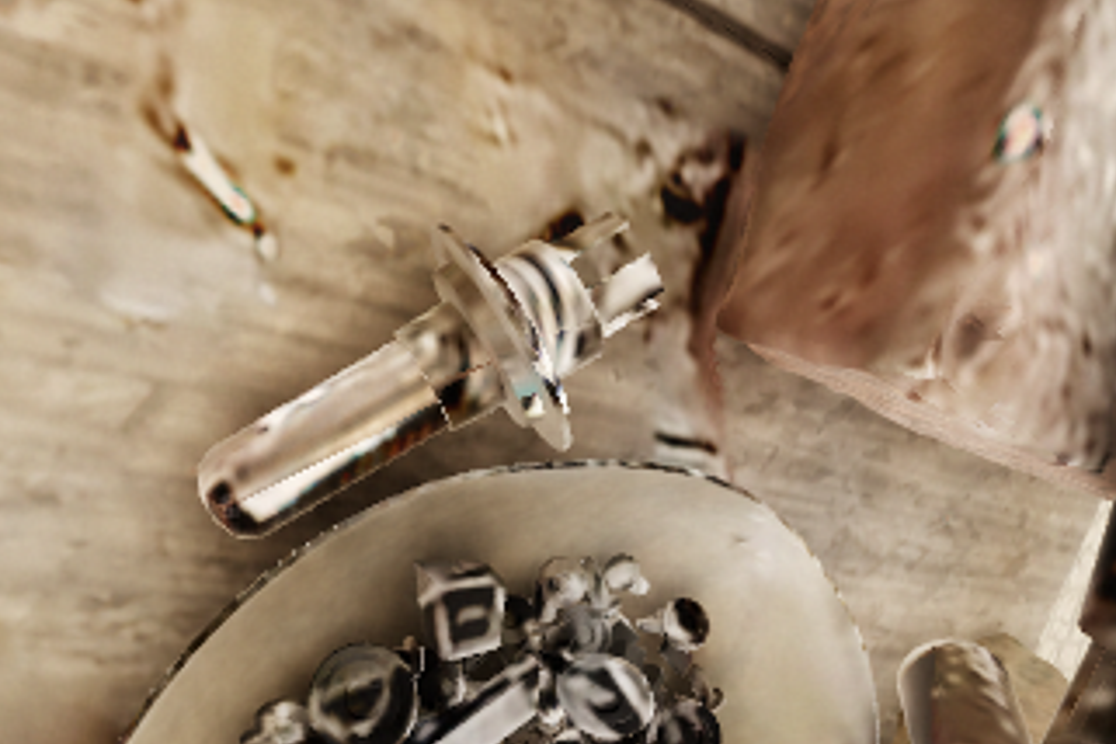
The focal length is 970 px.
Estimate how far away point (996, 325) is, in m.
0.158
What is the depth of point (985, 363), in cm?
16.1
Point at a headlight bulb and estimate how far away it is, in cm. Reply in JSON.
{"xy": [544, 311], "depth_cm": 14.7}
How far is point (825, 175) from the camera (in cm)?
17.8
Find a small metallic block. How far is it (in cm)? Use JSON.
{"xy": [478, 606], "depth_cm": 17.3}
